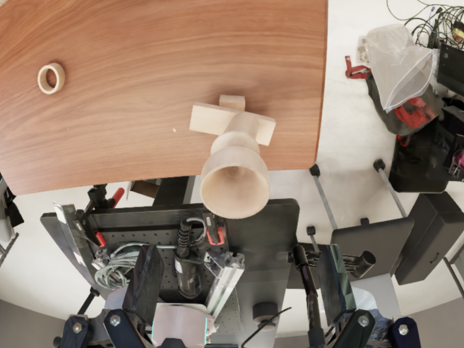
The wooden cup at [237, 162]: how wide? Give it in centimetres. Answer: 4.4 cm.
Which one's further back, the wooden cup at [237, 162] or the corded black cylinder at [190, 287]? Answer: The corded black cylinder.
